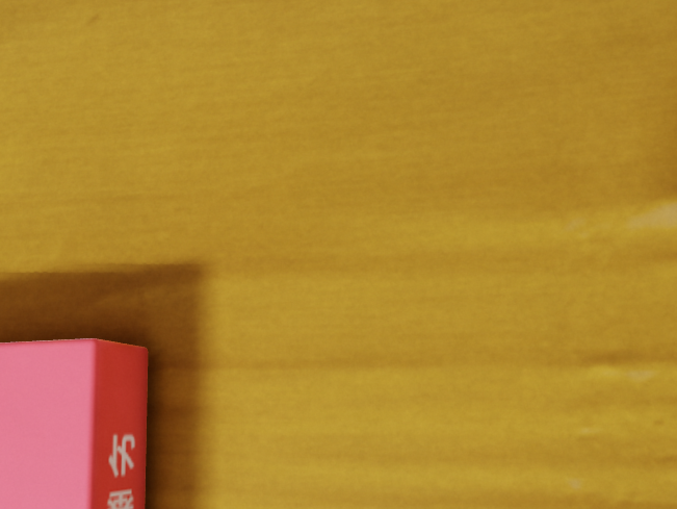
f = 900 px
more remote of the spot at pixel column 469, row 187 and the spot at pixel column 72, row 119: the spot at pixel column 72, row 119
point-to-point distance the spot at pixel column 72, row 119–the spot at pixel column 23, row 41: 2.8 cm
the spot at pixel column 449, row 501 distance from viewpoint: 18.7 cm
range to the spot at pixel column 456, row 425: 18.9 cm
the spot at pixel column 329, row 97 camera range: 21.1 cm
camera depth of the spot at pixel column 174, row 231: 21.5 cm
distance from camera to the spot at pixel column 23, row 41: 23.6 cm
